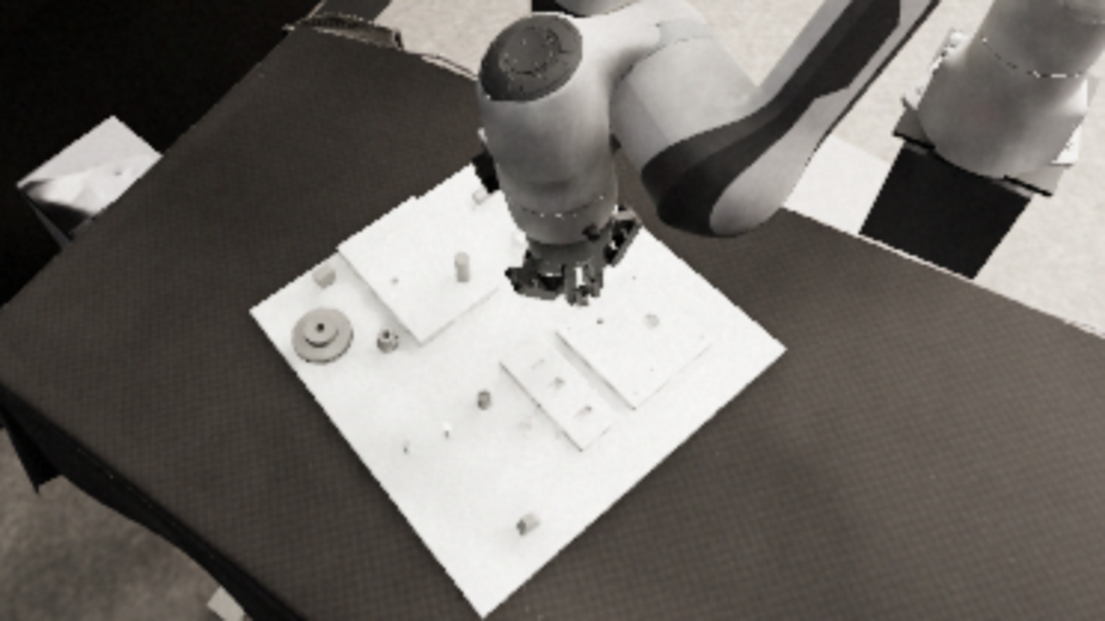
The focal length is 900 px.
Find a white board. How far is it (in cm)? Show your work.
Position in the image: (423, 435)
Opposite edges: (365, 464), (659, 241)
Size in pixels = √((659 - 365)² + (464 - 241)²) = 369 px
Real size ≈ 38.2 cm
Depth = focal length · real size / size in pixels = 900 · 38.2 / 369 = 93.2 cm
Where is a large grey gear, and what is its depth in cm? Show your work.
Position in the image: (313, 343)
Opposite edges: (291, 335), (352, 335)
Size in pixels = 352 - 291 = 61 px
Real size ≈ 6.2 cm
Depth = focal length · real size / size in pixels = 900 · 6.2 / 61 = 91.5 cm
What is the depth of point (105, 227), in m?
1.040
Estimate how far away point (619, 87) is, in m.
0.610
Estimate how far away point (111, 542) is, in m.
1.611
